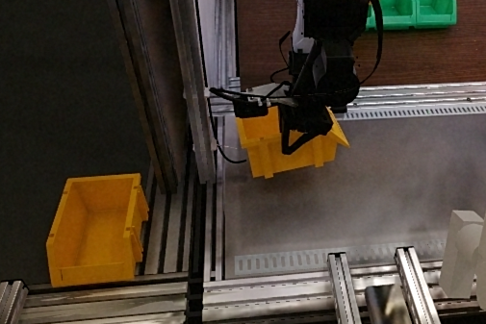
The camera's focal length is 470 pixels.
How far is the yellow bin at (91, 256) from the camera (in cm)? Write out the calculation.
Physical span ~ 14.1 cm
Opposite edges: (49, 233), (141, 226)
Apparent span = sqrt((141 - 49)**2 + (233 - 226)**2) = 92 px
Depth = focal length * physical span / apparent span = 470 * 14.1 / 92 = 72.0 cm
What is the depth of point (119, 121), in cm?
103.0
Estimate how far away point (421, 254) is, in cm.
79.8
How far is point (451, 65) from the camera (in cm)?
124.0
